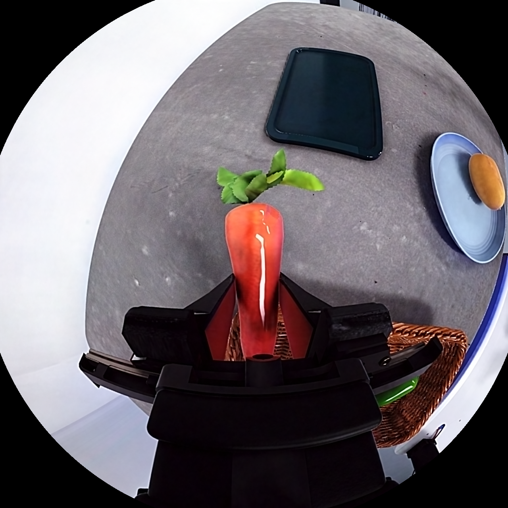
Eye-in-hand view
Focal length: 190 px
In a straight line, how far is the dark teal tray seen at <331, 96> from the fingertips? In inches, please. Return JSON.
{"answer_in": 11.2}
